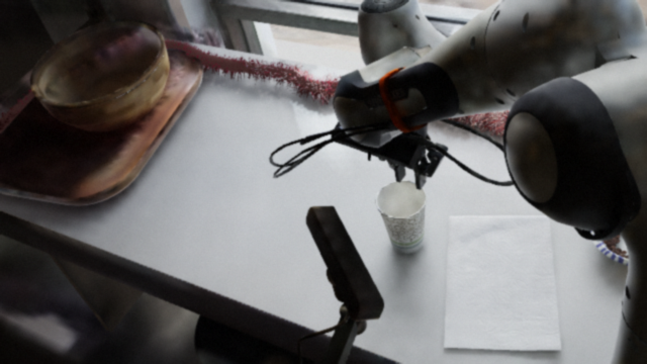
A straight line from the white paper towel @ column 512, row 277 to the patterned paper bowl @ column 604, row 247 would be 156 mm long.
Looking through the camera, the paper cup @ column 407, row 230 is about 1206 mm away.
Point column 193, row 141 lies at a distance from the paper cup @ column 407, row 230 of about 620 mm.
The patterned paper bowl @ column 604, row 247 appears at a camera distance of 1152 mm.
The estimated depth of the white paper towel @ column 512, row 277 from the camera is 1185 mm.
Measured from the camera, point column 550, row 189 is 494 mm away.
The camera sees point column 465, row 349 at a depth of 1114 mm.
